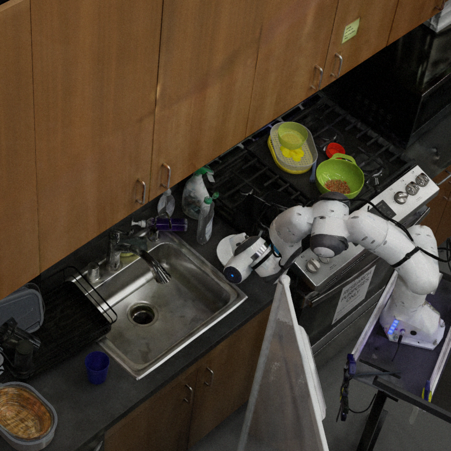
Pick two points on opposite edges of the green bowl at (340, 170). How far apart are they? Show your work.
Physical size ≈ 18.5 cm
Edges: (316, 171), (364, 179)
Size in pixels = sqrt((364 - 316)^2 + (179 - 171)^2) = 49 px
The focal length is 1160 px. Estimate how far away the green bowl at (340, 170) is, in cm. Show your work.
Distance = focal length * physical size / size in pixels = 1160 * 18.5 / 49 = 438.0 cm
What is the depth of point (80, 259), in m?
4.258
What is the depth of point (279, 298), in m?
3.665
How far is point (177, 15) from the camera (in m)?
3.272
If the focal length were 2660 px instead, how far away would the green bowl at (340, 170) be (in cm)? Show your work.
Distance = focal length * physical size / size in pixels = 2660 * 18.5 / 49 = 1004.3 cm
